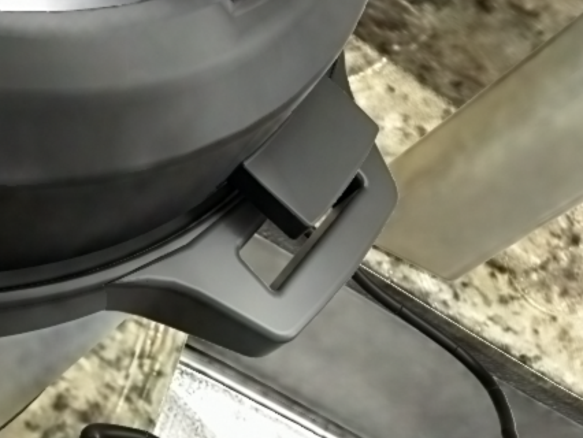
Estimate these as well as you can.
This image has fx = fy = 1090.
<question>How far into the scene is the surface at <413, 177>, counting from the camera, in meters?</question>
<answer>Estimated at 0.491 m.</answer>
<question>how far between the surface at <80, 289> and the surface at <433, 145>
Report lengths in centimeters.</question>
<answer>About 31.0 cm apart.</answer>
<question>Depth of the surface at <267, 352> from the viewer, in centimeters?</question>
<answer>22.6 cm, roughly.</answer>
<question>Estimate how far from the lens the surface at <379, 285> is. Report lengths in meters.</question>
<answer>I'd say 0.519 m.</answer>
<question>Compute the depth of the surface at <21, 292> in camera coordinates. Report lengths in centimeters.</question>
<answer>19.3 cm or so.</answer>
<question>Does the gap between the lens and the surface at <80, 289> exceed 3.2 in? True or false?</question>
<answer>true</answer>
